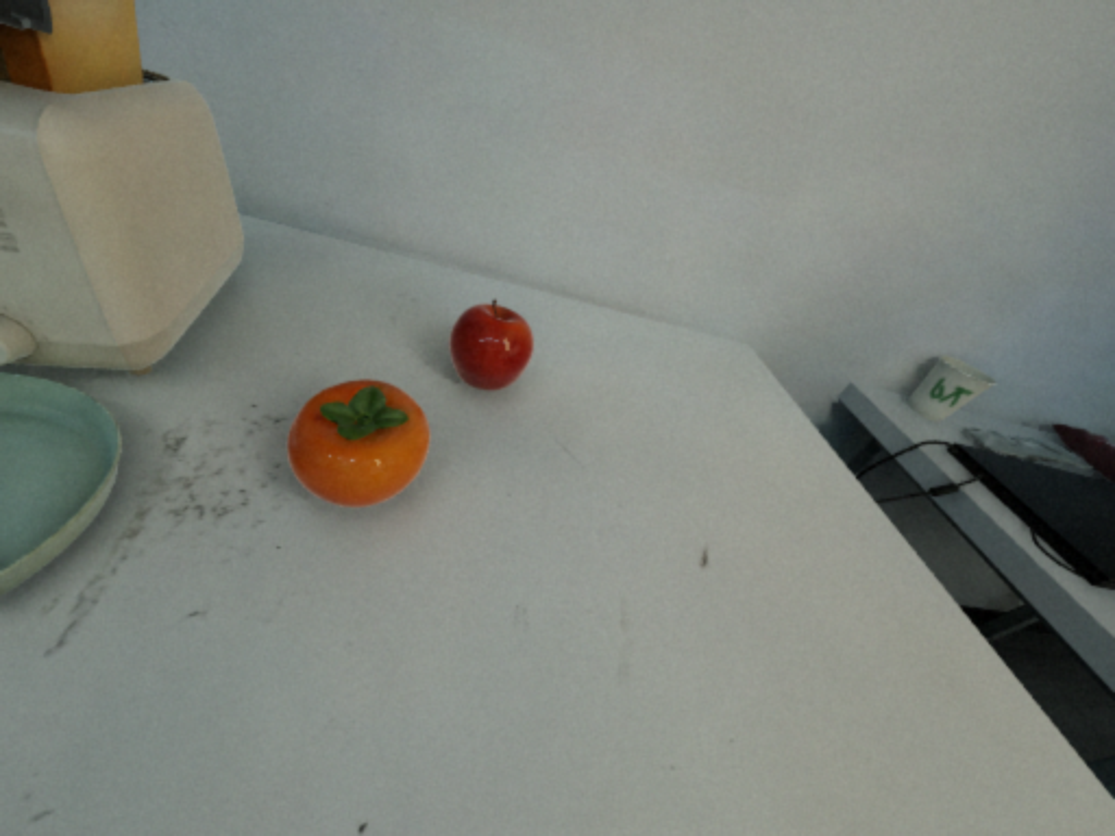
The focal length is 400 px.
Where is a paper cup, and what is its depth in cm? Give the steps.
Location: (939, 392)
Opposite edges: (930, 420), (972, 366)
Span in pixels = √((972 - 930)² + (420 - 366)²) = 68 px
Physical span ≈ 11.7 cm
Distance from the camera = focal length × physical span / span in pixels = 400 × 11.7 / 68 = 68.8 cm
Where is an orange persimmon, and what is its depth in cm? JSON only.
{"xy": [364, 466], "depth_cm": 22.3}
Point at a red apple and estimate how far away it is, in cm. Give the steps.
Location: (491, 329)
Opposite edges: (459, 315), (520, 376)
Span in pixels = √((520 - 459)² + (376 - 315)²) = 86 px
Physical span ≈ 7.5 cm
Distance from the camera = focal length × physical span / span in pixels = 400 × 7.5 / 86 = 34.9 cm
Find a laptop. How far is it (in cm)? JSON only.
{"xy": [1052, 514], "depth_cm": 51.9}
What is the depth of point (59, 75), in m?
0.221
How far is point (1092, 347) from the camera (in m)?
0.705
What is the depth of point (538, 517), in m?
0.294
